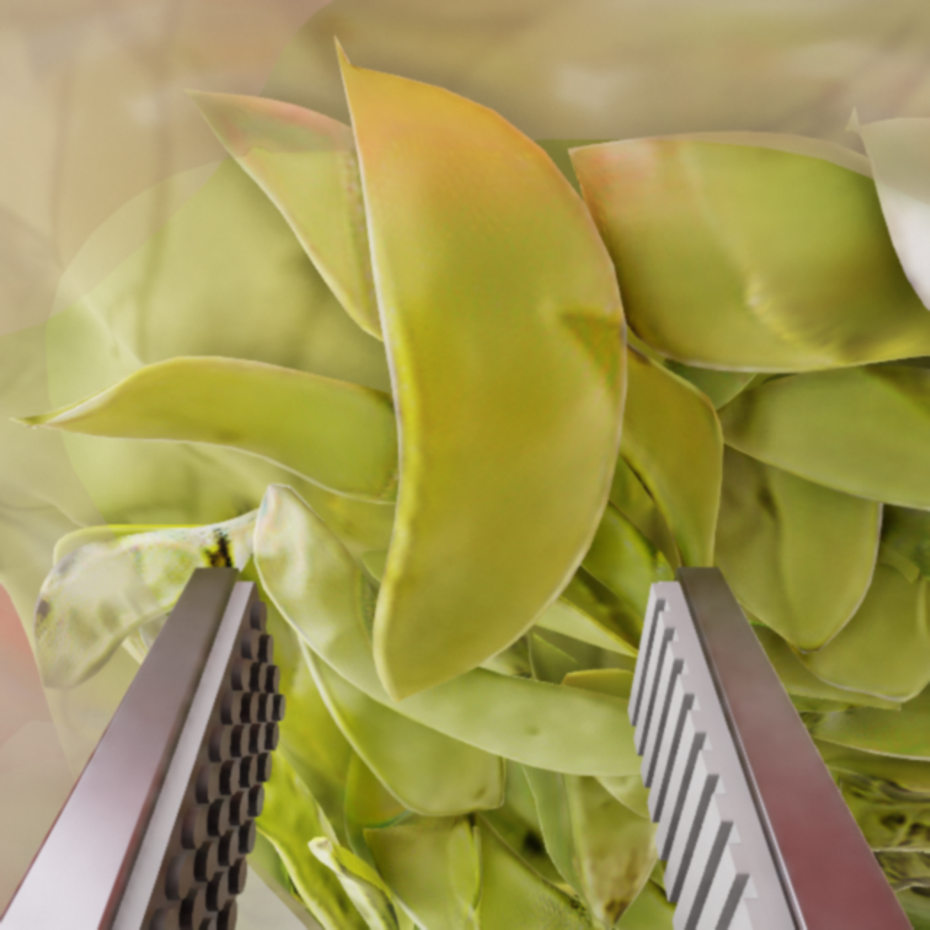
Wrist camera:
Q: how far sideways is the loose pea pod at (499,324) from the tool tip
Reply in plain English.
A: Measured left/right from the fingertips, the loose pea pod at (499,324) sits 0.2in right.
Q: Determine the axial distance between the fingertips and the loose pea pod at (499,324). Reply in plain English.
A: The forward distance from the fingertips along the gripper's axis to the loose pea pod at (499,324) is 0.8in.
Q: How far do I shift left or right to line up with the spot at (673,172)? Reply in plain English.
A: The lateral move that lines the hand up with the spot at (673,172) is 1.0in right.
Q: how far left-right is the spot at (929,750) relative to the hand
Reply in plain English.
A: The side offset from the fingertips to the spot at (929,750) works out to 3.8in right.
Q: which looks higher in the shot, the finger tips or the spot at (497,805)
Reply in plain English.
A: In the shot, the finger tips appear higher than the spot at (497,805).
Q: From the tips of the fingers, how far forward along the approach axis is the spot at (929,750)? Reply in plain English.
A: Only counting the approach direction, the spot at (929,750) is forward of the fingertip plane by 1.4in.
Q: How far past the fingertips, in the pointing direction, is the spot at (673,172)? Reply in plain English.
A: The forward offset of the spot at (673,172) from the gripper's fingertips along the approach axis is 1.2in.
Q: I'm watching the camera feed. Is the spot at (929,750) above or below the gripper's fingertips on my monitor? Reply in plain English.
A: The spot at (929,750) appears below the gripper's fingertips in the shot.
